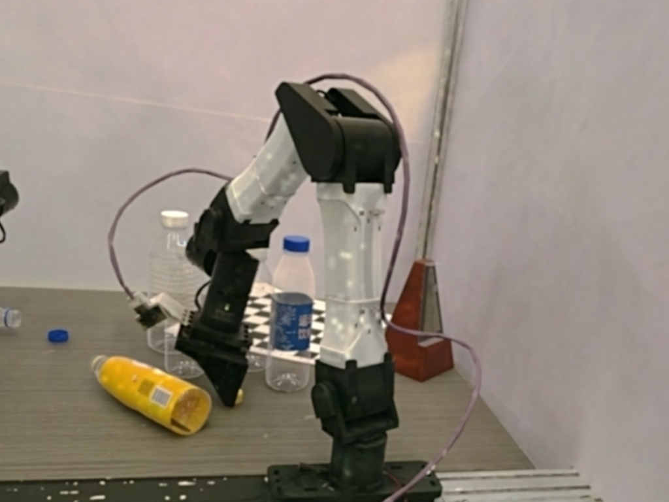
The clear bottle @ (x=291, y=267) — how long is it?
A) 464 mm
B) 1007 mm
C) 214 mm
C)
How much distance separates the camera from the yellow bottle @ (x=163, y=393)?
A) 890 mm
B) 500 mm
A)
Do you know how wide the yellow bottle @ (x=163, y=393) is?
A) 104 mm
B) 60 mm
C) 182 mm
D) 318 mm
B)
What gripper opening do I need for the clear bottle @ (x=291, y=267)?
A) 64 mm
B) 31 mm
A)
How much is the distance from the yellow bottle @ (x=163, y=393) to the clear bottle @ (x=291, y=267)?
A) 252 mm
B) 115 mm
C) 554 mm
A)
